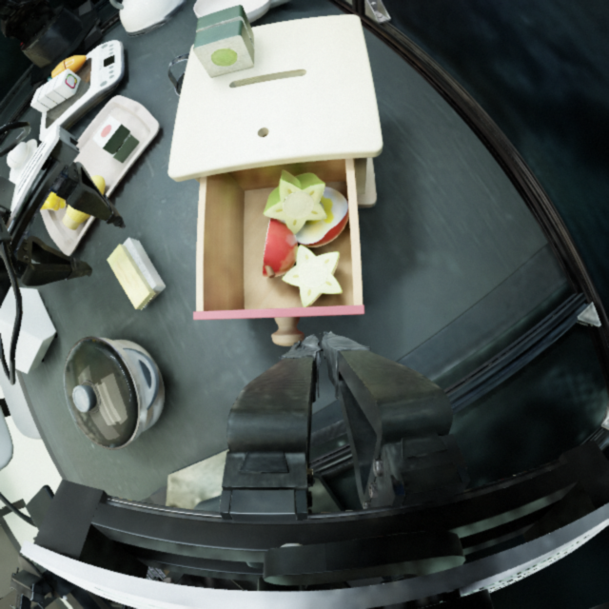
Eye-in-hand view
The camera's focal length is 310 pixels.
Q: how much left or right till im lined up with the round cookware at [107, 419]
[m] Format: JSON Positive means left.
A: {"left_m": 0.196}
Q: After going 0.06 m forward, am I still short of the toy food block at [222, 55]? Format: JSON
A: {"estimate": true}
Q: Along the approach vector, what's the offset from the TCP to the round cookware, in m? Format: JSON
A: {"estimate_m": 0.046}
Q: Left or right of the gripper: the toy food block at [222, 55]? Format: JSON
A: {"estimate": "left"}
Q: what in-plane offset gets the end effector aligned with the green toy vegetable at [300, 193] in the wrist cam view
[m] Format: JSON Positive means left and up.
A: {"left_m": 0.006, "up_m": 0.051}
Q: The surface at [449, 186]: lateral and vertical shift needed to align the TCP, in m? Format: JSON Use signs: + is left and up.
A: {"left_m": -0.143, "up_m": 0.057}
